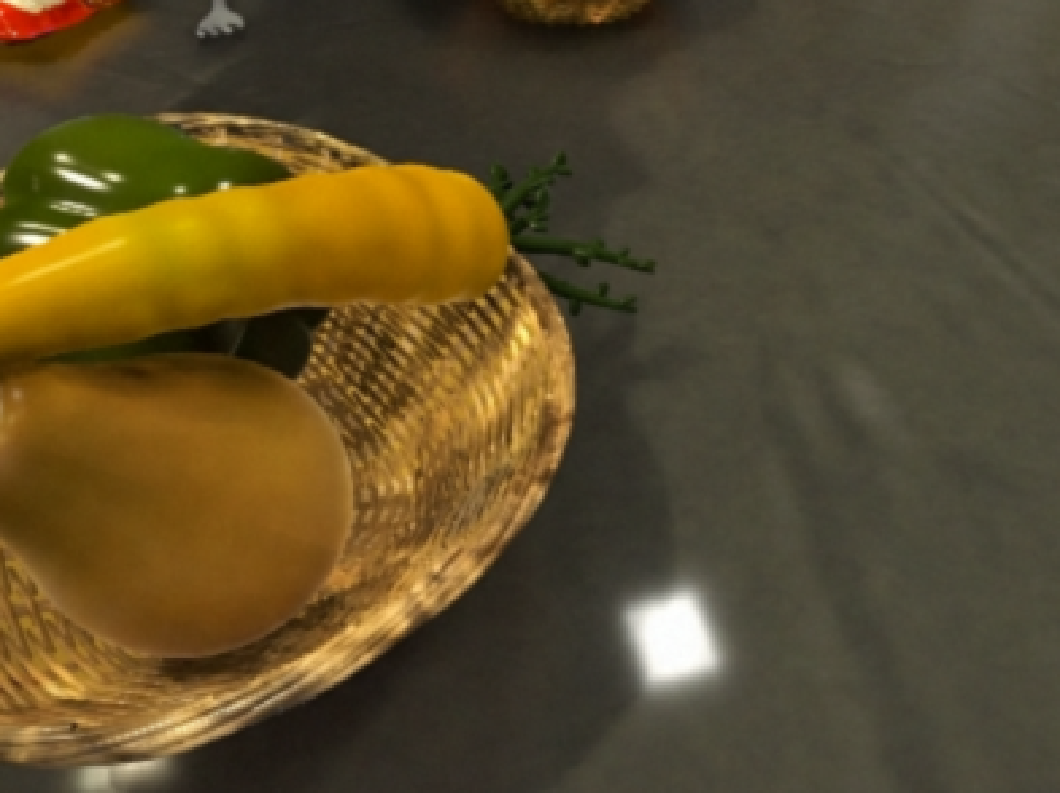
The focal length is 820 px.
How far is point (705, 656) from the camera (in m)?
0.21
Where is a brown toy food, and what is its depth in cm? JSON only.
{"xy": [252, 521], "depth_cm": 15.9}
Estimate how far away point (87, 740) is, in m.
0.13
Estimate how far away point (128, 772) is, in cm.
18.8
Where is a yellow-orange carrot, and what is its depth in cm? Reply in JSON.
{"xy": [470, 238], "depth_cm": 20.0}
